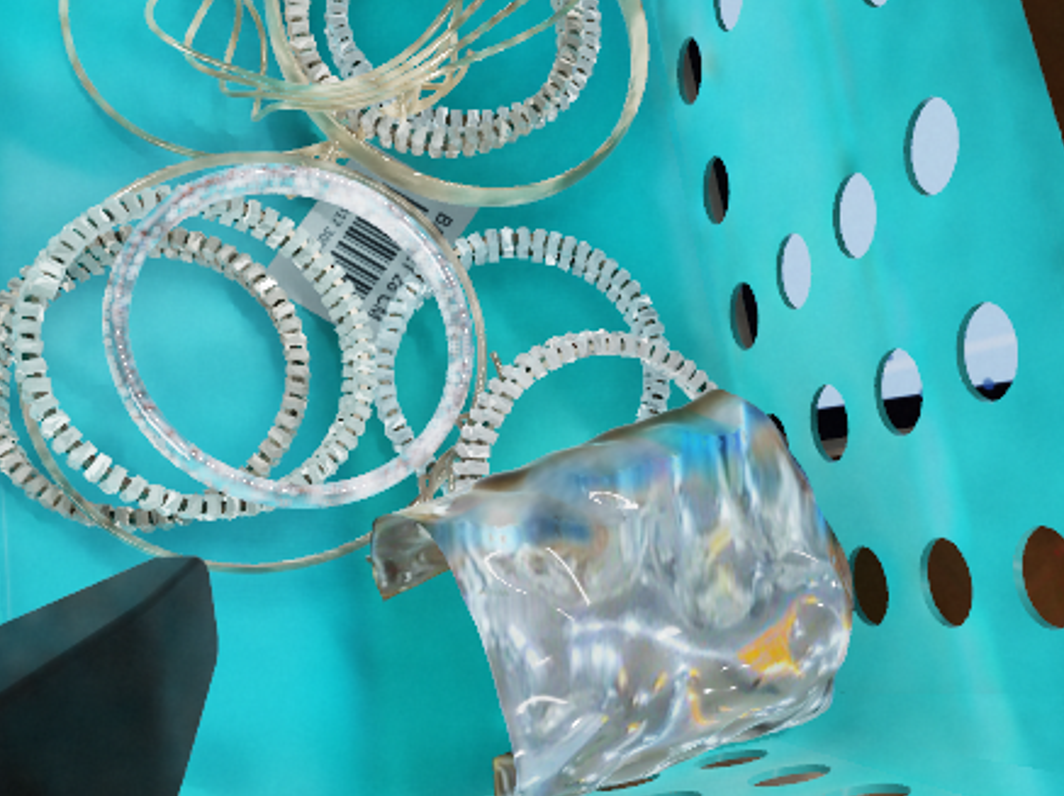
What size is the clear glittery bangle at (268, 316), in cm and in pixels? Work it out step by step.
Real size ≈ 6.8 cm
Edge pixels: (156, 204), (418, 467)
Size in the image = √((418 − 156)² + (467 − 204)²) = 371 px
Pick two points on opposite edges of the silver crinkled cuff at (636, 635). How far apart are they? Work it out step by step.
Real size ≈ 5.8 cm
Edge pixels: (565, 449), (684, 761)
Size in the image = √((684 − 565)² + (761 − 449)²) = 334 px
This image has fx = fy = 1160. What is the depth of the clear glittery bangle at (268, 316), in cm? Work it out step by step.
Depth = focal length × real size / size in the image = 1160 × 6.8 / 371 = 21.3 cm
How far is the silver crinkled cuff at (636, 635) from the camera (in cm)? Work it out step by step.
Depth = focal length × real size / size in the image = 1160 × 5.8 / 334 = 20.1 cm
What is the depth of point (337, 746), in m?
0.236
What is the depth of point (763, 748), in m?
0.238
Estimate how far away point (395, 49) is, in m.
0.279
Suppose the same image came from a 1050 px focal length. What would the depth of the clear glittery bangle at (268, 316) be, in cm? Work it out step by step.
Depth = focal length × real size / size in the image = 1050 × 6.8 / 371 = 19.2 cm
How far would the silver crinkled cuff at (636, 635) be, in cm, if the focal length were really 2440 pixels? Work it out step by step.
Depth = focal length × real size / size in the image = 2440 × 5.8 / 334 = 42.4 cm
